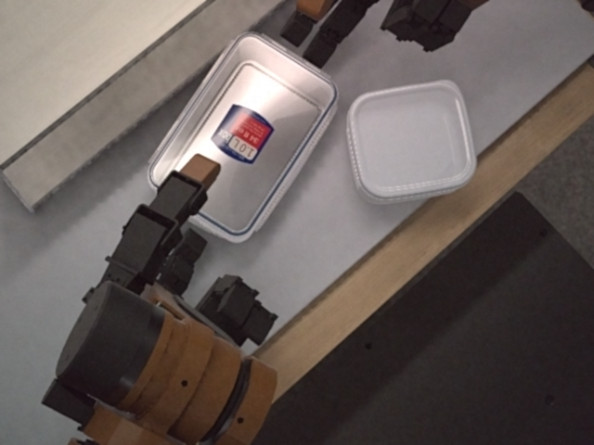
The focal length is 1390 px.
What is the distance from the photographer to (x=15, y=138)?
1.241 m

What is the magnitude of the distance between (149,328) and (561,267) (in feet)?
2.801

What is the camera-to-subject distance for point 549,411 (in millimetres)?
1662

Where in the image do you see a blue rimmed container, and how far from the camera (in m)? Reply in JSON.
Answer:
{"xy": [273, 91], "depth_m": 1.401}

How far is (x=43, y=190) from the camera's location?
4.682 feet

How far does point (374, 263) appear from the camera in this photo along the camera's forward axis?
1465 millimetres

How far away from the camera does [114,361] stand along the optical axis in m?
0.940

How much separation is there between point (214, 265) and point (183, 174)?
0.253m

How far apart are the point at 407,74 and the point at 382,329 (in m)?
0.340

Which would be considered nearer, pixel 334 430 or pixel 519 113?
pixel 519 113

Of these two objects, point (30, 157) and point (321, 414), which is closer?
point (30, 157)

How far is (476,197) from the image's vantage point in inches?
58.41

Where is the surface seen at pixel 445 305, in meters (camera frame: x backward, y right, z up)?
(-1.677, 0.179, -0.100)

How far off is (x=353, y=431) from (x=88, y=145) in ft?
1.571

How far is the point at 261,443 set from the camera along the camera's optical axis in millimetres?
1636

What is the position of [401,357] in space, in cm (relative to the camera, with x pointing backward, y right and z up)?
(-166.3, 12.5, -16.1)

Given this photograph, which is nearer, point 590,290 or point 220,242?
point 220,242

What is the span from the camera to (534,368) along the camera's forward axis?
1670mm
